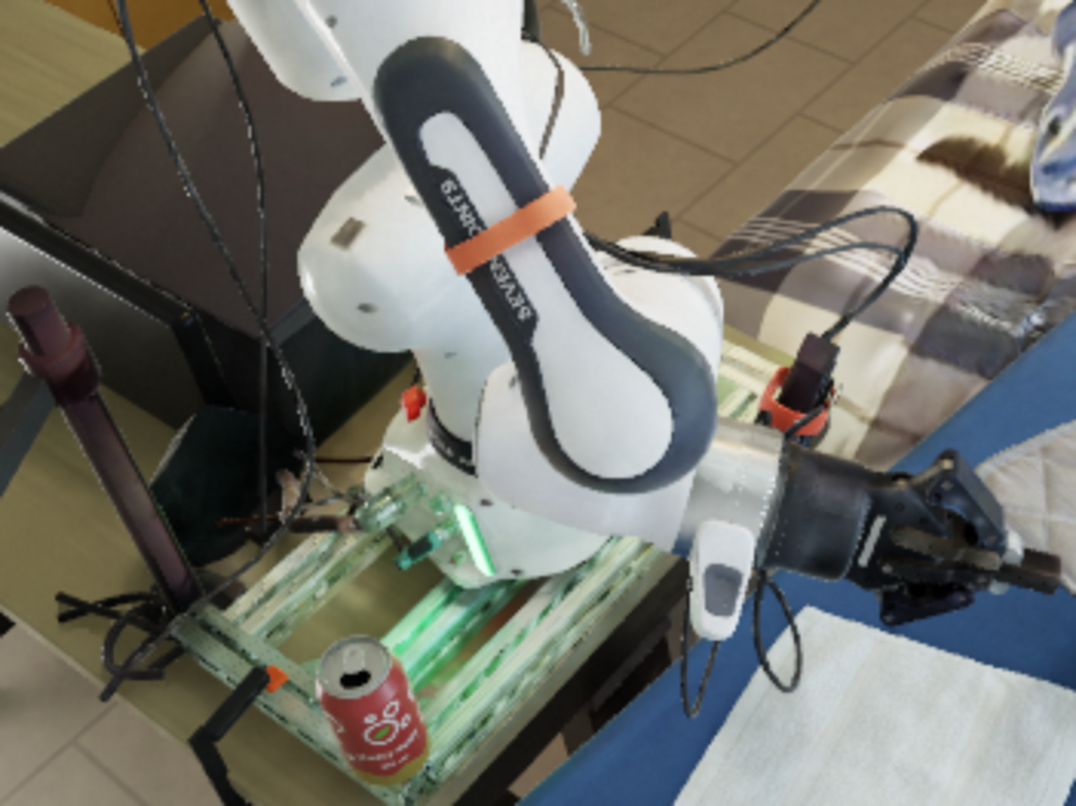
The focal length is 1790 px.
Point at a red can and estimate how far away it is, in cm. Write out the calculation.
Pixel: (375, 715)
Endpoints: (331, 729), (413, 692)
Size in pixels = √((413 - 331)² + (729 - 692)²) = 90 px
Actual size ≈ 6.4 cm
Depth = focal length × actual size / size in pixels = 1790 × 6.4 / 90 = 127.3 cm
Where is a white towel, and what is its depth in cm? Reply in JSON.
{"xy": [853, 783], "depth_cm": 120.3}
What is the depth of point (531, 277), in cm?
90.5
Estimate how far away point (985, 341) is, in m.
1.676
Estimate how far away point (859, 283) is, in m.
1.740
